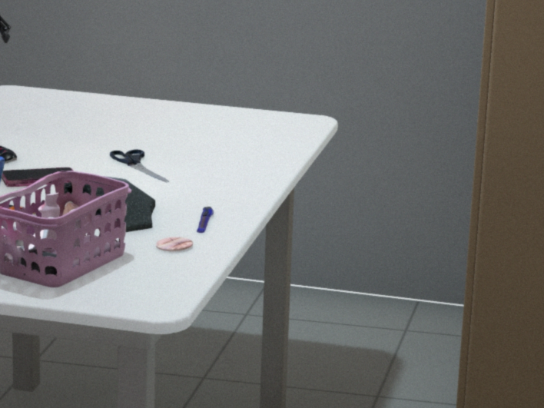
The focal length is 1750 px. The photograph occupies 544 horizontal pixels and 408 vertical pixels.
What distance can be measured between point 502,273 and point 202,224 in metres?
0.634

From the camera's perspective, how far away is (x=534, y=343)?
3571mm

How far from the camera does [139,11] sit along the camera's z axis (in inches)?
198.57

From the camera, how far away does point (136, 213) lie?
3378mm

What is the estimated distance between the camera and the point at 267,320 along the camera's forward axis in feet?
13.783

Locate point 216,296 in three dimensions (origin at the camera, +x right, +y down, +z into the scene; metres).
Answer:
(-0.162, 0.271, 5.089)

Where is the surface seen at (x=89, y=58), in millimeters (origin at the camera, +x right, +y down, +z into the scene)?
(-536, -426, 5126)

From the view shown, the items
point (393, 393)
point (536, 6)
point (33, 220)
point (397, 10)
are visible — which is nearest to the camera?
point (33, 220)

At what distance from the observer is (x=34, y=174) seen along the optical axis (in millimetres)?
3607

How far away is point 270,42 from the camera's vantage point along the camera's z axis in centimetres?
498.0

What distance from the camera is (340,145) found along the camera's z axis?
16.487ft

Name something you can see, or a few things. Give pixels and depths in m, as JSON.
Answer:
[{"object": "large black handled scissors", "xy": [133, 160], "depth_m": 3.739}, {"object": "pink plastic basket", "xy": [64, 242], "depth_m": 3.026}]

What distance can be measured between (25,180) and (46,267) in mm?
568

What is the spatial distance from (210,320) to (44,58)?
0.941m

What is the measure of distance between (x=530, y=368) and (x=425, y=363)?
1.108m

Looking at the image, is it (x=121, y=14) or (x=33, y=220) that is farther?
(x=121, y=14)

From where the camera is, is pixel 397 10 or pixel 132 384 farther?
pixel 397 10

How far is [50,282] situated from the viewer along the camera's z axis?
9.983 feet
